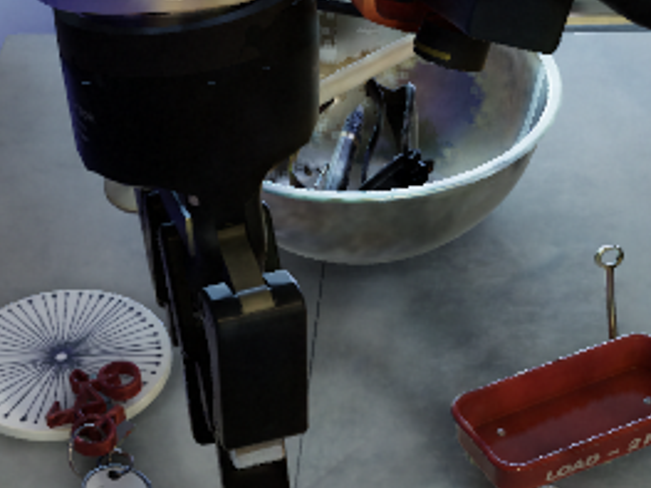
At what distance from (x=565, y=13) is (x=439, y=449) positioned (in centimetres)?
30.7

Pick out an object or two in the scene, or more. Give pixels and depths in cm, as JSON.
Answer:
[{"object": "red wagon", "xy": [587, 395], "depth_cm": 71.5}, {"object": "red bicycle key fob", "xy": [92, 414], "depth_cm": 72.5}, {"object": "white key tag", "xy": [117, 484], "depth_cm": 70.6}]

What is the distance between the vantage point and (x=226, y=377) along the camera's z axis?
0.474 m

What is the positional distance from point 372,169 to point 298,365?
428 millimetres

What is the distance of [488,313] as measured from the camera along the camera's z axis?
2.629 ft

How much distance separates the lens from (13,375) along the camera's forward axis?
76.1 centimetres

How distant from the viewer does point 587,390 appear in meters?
0.717

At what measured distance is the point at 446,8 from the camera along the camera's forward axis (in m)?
0.471

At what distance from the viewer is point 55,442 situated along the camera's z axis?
736 millimetres

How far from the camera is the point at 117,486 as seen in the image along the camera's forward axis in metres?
0.705

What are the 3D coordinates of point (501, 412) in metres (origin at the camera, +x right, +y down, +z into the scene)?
(0.074, 0.072, 0.704)

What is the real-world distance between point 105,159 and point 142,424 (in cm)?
28.3

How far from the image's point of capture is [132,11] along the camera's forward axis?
0.445 metres

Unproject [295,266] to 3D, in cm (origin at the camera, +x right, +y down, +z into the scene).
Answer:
(-1.5, 1.1, 83.6)
